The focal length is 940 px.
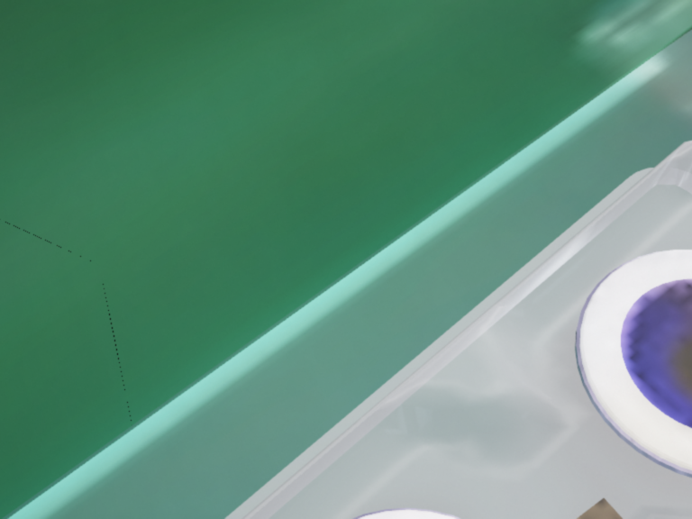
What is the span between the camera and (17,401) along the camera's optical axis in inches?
6.60

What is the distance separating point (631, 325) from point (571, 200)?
0.135ft

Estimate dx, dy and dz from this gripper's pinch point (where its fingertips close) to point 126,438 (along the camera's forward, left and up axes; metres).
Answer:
(0.096, 0.041, -0.006)

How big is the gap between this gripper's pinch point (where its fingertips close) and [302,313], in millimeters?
111

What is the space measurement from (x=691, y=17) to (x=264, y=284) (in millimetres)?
121

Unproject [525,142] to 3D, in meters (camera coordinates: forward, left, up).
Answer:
(0.201, -0.038, 0.025)

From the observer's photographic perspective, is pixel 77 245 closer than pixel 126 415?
No

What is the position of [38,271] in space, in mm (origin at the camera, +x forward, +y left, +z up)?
(183, 61, -2)

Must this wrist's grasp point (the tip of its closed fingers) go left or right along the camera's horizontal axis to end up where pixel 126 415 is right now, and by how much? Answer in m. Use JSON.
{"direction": "left", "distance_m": 0.042}

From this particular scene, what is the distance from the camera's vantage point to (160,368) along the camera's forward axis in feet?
0.561

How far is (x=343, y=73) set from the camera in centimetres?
21.3

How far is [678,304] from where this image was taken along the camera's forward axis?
160mm

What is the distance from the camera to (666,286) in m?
0.162

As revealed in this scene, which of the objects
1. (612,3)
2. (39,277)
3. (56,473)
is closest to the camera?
(56,473)

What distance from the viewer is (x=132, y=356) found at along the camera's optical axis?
0.173 m

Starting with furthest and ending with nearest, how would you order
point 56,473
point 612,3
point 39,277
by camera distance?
point 612,3, point 39,277, point 56,473

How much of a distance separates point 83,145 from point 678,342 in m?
0.126

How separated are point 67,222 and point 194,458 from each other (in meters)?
0.060

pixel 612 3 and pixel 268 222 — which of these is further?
pixel 612 3

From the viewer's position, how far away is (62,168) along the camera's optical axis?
0.198 metres

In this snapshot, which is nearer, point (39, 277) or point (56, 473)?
point (56, 473)

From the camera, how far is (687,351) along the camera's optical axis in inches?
6.10

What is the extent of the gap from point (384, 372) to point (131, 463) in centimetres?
4.7

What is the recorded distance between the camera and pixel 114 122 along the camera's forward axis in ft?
0.675

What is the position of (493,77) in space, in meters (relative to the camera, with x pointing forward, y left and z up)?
(0.212, -0.033, 0.041)

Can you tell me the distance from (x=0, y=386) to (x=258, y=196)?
6.3cm
